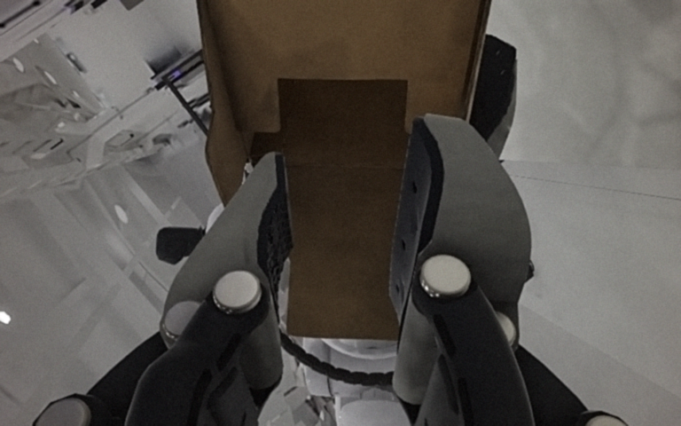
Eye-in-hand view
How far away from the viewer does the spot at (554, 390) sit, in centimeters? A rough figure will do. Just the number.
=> 9
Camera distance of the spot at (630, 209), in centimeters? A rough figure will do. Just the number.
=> 172
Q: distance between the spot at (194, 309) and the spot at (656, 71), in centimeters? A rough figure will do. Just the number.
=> 31
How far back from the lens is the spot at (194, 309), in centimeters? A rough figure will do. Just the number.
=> 9
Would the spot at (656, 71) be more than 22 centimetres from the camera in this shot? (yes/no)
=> Yes.
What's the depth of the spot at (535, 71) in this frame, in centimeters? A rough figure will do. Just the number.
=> 40
